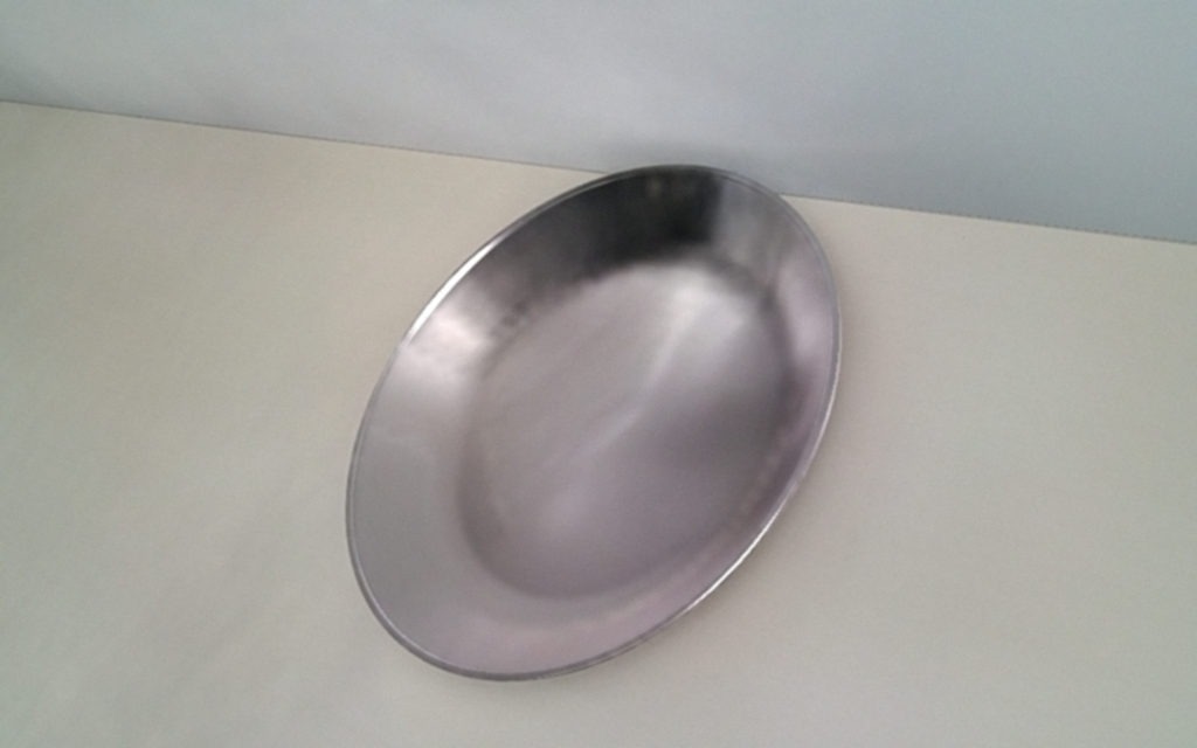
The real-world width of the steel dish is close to 7.6 inches.
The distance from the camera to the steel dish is 18.9 inches.
